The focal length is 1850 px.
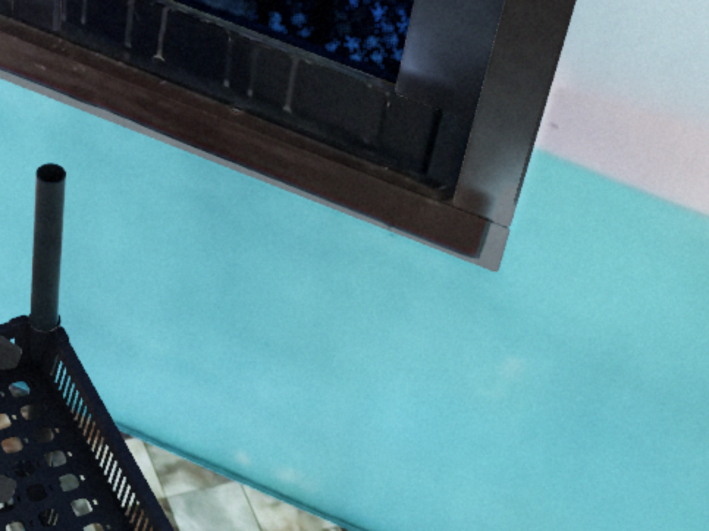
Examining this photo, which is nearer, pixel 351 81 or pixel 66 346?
pixel 66 346

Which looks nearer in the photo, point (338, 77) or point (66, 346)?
point (66, 346)

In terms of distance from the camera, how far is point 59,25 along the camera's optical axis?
1338 millimetres

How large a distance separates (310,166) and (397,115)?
7.8 cm

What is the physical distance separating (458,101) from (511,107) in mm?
51

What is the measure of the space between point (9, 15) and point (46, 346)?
0.30 metres

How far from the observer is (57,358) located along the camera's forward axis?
1166 mm

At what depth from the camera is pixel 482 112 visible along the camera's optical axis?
3.975 ft

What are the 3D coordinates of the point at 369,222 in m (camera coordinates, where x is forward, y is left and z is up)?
(1.316, -0.010, 0.031)

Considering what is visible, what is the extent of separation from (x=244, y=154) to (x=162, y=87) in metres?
0.08

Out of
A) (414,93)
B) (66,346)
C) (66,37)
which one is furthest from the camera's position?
(66,37)

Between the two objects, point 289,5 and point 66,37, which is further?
point 66,37

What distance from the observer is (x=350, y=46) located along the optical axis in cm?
125.7

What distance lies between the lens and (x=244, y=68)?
4.238 ft

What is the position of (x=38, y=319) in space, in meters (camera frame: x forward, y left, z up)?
(1.158, 0.198, -0.034)

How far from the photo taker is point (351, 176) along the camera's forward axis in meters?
1.29

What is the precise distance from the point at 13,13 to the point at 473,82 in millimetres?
355

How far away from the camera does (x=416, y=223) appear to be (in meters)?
1.30

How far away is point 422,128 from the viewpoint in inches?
49.83

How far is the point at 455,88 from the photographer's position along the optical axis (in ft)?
4.04

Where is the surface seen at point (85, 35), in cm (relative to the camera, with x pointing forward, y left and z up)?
(133.0, 19.4, 16.6)

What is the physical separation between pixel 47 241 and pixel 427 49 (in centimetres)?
28.9

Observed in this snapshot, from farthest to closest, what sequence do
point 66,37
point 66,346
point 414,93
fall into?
point 66,37, point 414,93, point 66,346
